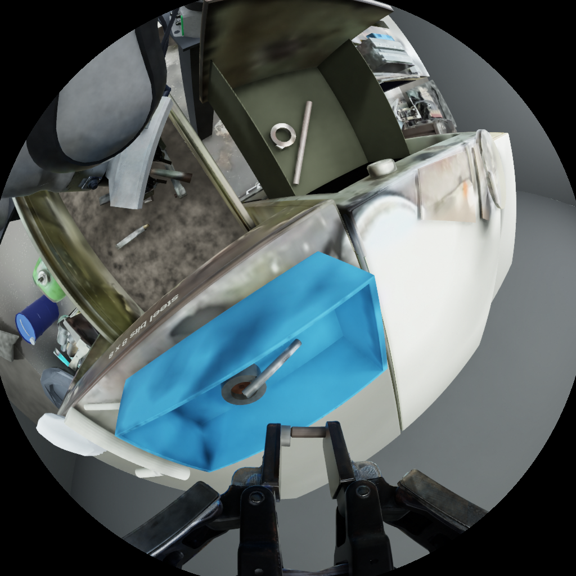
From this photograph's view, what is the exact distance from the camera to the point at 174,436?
0.367 ft

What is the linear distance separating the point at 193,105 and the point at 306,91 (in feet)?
1.997

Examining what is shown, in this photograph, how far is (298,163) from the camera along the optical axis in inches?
17.77

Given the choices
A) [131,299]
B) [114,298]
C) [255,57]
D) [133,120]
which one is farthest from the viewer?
[131,299]

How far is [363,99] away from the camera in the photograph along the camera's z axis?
35.7cm

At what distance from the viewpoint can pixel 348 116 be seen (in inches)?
17.43

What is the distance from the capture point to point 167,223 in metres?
0.410

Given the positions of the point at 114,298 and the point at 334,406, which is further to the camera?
the point at 114,298

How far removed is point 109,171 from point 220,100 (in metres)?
0.288

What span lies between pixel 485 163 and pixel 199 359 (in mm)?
439

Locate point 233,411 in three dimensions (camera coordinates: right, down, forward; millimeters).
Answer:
(-48, 108, 155)

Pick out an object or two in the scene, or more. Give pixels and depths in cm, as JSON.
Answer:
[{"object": "bolt", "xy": [290, 432], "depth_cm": 8.9}, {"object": "long pinkish-grey rod", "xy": [306, 123], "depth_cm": 41.1}, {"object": "small steel pin", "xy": [255, 385], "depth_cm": 12.4}, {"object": "grey metal ring", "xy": [292, 138], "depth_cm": 41.8}]

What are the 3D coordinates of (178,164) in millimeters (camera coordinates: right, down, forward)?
(-249, -281, 368)

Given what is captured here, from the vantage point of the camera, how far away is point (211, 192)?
42.3cm

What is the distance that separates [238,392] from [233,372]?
0.070 meters

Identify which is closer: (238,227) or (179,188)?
(179,188)

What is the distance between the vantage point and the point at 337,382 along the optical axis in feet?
0.456

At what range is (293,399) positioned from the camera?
14.3 cm
